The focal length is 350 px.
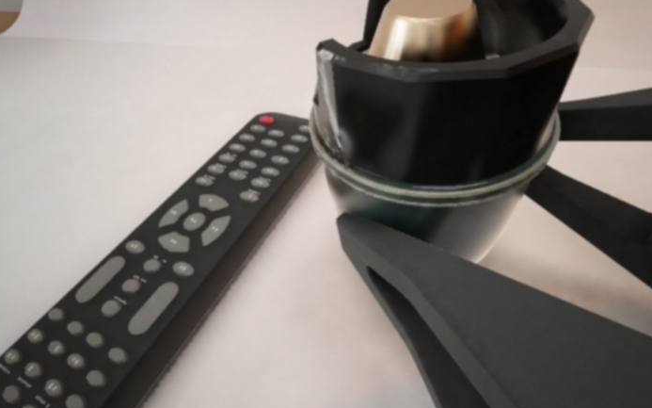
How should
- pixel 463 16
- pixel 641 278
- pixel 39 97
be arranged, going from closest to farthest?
1. pixel 463 16
2. pixel 641 278
3. pixel 39 97

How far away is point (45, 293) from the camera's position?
16.1 cm

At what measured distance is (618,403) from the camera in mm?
35

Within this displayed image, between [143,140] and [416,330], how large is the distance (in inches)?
8.47

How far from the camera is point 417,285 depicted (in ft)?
0.205

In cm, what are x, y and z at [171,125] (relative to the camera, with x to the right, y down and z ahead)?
(-10.4, -5.3, 23.9)

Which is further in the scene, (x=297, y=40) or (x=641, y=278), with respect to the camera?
(x=297, y=40)

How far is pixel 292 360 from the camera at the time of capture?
5.02 inches

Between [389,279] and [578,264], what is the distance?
10.6 cm

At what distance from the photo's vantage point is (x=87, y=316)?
0.129 m

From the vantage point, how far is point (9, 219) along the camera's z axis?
197 mm

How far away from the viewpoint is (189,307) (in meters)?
0.130

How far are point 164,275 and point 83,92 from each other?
9.17 inches

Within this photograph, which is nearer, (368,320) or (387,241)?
(387,241)

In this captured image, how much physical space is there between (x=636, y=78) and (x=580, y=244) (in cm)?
14.9

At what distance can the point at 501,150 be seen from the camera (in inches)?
2.59

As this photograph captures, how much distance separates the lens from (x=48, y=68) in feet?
1.077

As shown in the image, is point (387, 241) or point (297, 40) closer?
point (387, 241)

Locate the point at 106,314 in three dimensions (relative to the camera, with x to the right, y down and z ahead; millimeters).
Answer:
(-77, 39, 127)

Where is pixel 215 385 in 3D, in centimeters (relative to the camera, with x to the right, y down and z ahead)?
(-3.8, 6.3, 12.5)

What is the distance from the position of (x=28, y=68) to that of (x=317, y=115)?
1.267 feet

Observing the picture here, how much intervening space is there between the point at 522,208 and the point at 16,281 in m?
0.236

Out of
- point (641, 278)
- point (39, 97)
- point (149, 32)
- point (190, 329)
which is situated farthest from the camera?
point (149, 32)
